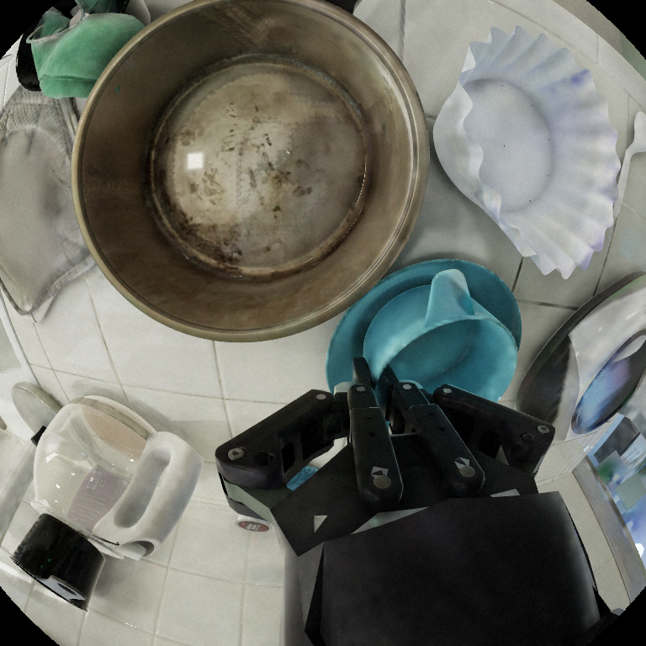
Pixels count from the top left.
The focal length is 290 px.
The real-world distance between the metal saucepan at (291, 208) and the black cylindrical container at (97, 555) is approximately 12.1 inches.
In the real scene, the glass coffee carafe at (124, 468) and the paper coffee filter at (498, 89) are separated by 15.6 inches, point to point.
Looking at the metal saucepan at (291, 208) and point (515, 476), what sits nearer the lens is point (515, 476).
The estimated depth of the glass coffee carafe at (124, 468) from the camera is 7.2 inches.
